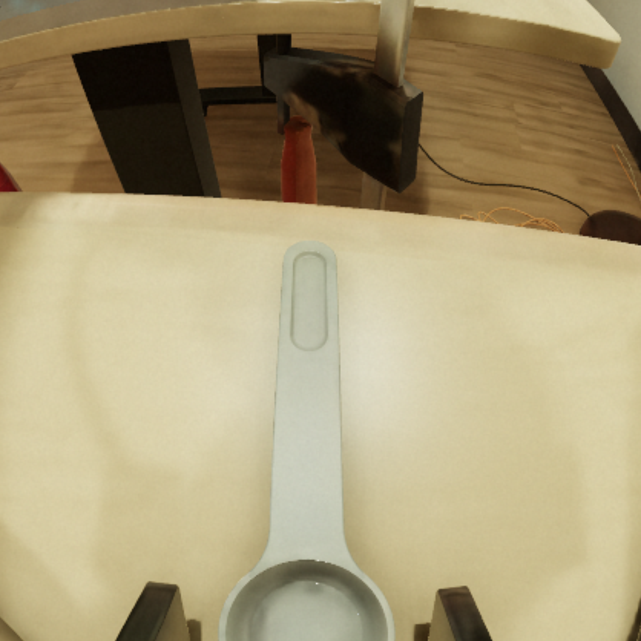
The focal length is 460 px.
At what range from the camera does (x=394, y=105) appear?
205 millimetres

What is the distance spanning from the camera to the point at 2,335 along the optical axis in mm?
149

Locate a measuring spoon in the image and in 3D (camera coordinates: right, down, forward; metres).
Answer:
(341,627), at (0.005, 0.082, 0.103)

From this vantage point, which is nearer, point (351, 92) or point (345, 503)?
point (345, 503)

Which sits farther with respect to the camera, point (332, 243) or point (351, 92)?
point (351, 92)

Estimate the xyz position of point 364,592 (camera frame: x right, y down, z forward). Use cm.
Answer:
(1.1, 6.9, 10.3)

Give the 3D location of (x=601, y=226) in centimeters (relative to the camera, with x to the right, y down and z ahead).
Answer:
(82.9, -26.4, 115.6)

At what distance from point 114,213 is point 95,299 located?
4.3 centimetres

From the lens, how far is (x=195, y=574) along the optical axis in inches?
4.45

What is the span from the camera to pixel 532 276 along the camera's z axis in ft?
0.533

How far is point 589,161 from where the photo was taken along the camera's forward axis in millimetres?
1338

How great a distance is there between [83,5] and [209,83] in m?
1.566

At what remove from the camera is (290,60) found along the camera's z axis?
23.3 centimetres

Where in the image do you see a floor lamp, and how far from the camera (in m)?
(632, 224), 1.163 m

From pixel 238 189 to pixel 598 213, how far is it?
108.0cm

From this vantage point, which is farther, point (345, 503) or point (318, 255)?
point (318, 255)

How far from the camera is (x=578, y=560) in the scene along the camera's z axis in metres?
0.112

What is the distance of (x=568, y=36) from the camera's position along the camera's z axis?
0.183 metres

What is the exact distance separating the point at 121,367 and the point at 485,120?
1.598 meters
